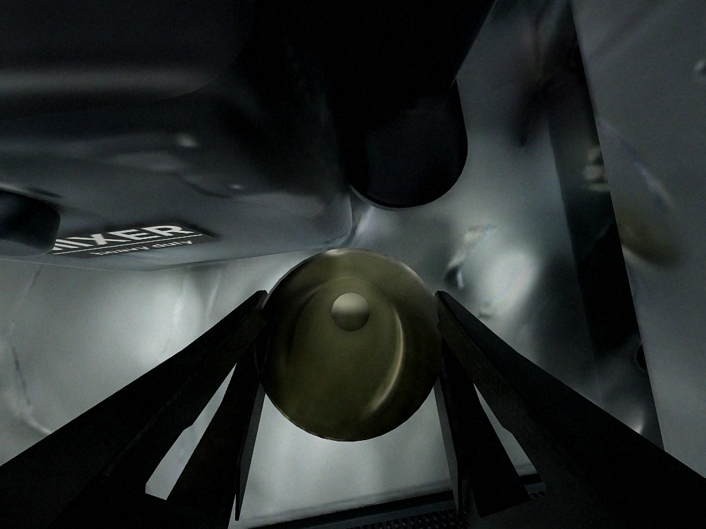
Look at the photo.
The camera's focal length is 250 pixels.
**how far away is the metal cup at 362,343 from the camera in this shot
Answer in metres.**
About 0.130 metres.

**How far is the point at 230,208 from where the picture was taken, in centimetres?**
About 9.6 centimetres.

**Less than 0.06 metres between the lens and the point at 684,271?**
No.

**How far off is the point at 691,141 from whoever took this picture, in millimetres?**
About 119 millimetres.

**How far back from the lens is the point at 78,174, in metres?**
About 0.063 metres.

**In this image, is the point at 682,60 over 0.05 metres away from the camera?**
Yes.

